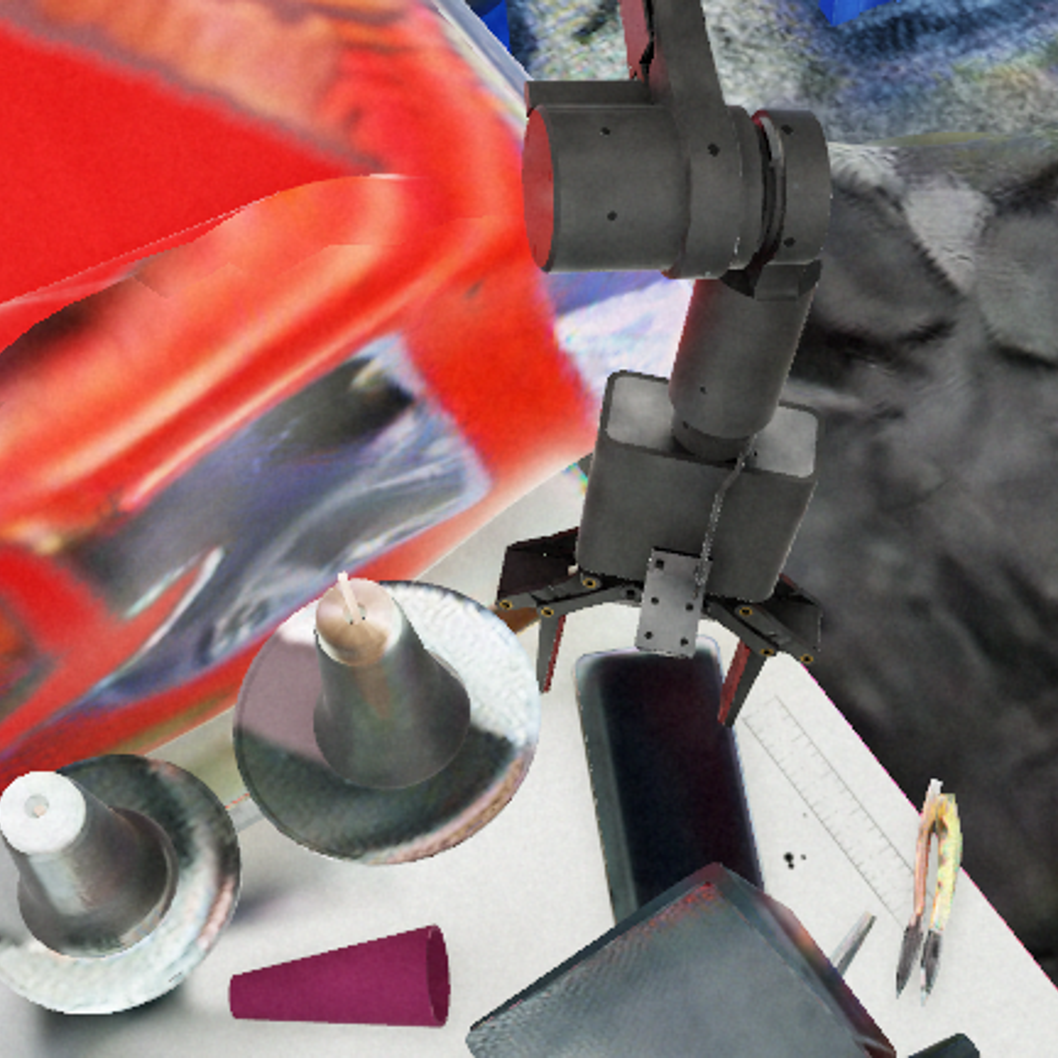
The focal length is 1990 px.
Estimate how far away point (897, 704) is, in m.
1.462
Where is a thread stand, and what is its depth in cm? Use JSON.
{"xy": [273, 691], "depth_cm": 84.3}
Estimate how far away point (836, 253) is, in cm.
169.1
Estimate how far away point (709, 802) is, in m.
1.034
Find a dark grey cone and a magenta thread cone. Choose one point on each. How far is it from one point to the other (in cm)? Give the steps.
Dark grey cone: at (94, 907), depth ≈ 75.5 cm
Magenta thread cone: at (378, 966), depth ≈ 95.6 cm
Gap across the image ≈ 9.2 cm
Depth gap = 95.6 − 75.5 = 20.1 cm
Distance = √(gap across the image² + depth gap²) = √(9.2² + 20.1²) = 22.1 cm
